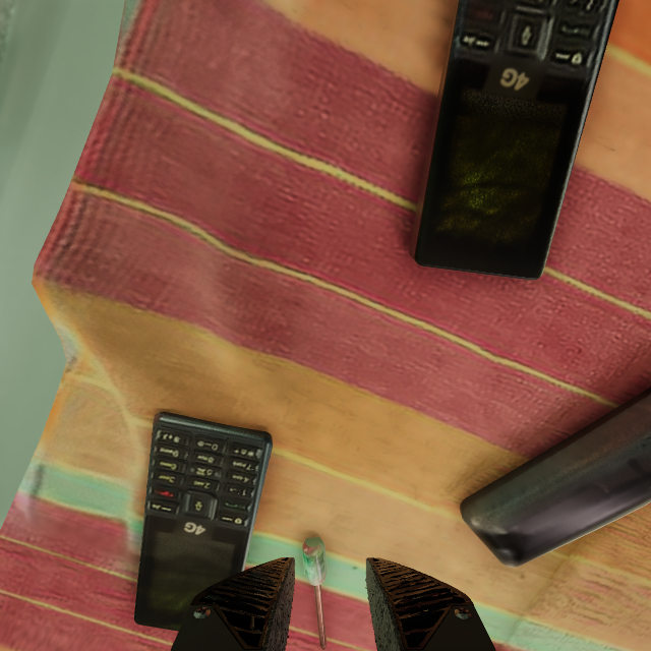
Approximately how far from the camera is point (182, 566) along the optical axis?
0.737 feet

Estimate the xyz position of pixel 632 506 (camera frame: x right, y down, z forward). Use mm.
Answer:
(140, 82, 207)

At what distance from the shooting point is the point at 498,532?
0.216m

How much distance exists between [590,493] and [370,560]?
0.350 ft

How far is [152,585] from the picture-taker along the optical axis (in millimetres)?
228

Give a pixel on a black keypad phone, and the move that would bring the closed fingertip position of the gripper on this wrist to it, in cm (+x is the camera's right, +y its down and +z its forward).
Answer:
(521, 183), offset (7.0, -15.1, -1.9)

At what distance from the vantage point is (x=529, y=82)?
15.7 centimetres

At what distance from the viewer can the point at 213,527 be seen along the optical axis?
218 millimetres

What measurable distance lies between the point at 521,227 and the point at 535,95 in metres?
0.045

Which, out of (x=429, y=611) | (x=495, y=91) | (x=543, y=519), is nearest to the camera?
(x=429, y=611)

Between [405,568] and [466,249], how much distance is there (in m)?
0.121

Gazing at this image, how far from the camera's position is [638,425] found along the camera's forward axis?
7.80 inches

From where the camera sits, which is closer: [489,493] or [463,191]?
[463,191]

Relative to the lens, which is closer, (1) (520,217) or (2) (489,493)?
(1) (520,217)

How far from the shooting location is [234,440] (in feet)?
0.672

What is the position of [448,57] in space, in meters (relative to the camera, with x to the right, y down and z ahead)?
(0.042, -0.092, 0.156)

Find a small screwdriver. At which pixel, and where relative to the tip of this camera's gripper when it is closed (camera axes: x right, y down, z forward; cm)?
(313, 569), offset (-0.8, 2.3, 4.3)

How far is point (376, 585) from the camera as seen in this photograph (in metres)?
0.155

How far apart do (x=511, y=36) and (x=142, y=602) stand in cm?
29.5
